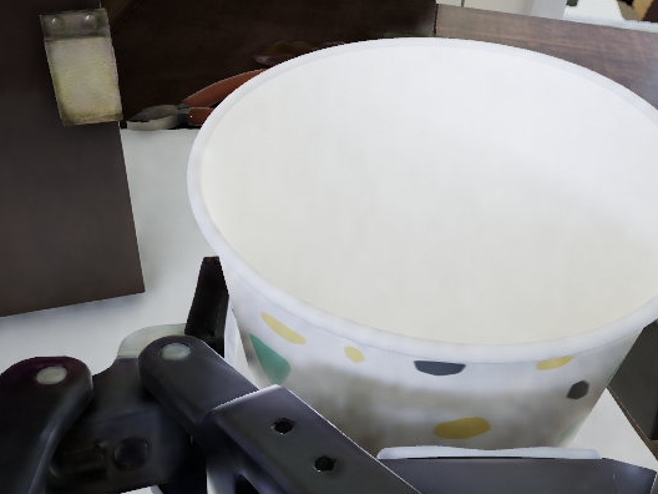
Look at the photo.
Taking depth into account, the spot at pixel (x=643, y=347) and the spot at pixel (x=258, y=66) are 37.1 centimeters apart.
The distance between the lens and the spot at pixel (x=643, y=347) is 13.9 centimeters.
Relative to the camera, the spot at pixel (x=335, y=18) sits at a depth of 52.7 centimeters.
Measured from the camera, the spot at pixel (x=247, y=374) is 28.4 centimeters away.
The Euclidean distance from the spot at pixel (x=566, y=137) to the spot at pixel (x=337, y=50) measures 5.2 centimeters.
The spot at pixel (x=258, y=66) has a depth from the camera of 46.8 centimeters.
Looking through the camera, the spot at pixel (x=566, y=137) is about 15.6 centimeters away.
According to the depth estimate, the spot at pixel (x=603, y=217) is 15.1 centimeters from the camera.
